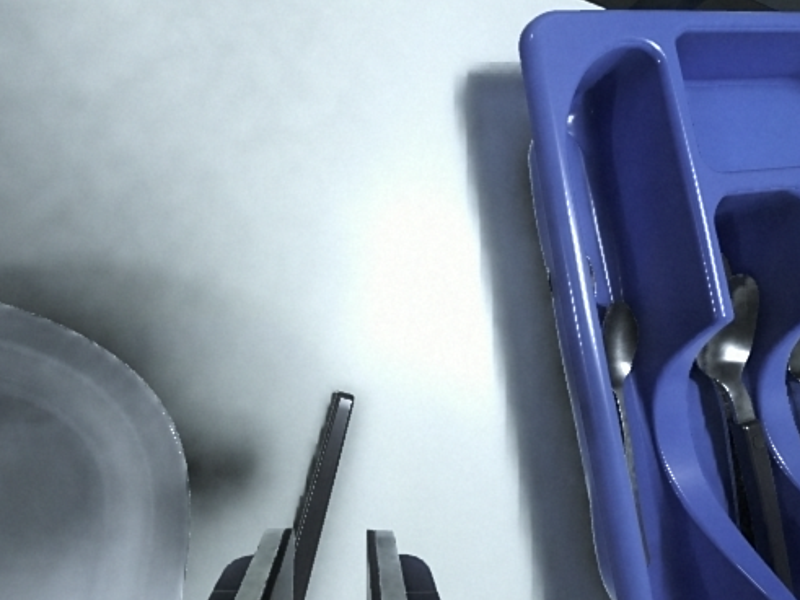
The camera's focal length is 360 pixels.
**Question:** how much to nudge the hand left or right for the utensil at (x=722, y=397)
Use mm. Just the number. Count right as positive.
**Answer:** 205

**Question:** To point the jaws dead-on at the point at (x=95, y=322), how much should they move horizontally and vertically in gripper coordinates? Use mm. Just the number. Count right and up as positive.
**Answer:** [-119, 59]

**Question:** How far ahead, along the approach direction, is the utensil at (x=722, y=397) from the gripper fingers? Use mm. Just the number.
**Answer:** 108

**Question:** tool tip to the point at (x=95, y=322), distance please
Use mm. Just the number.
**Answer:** 153

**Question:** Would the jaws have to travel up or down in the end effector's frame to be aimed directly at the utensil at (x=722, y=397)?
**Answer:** up

